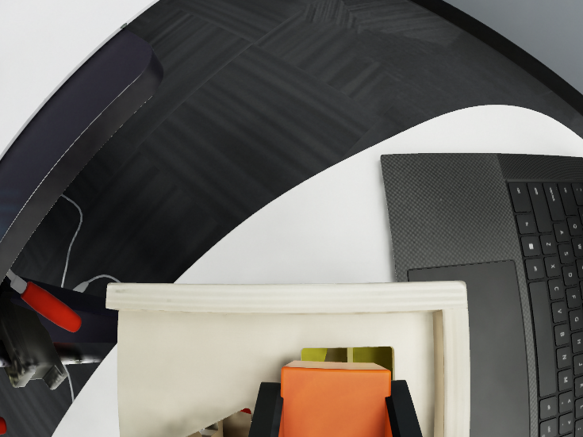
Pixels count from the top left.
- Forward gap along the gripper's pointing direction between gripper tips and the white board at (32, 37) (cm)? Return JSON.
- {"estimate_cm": 11.8}
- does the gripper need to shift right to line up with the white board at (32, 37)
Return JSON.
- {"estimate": false}
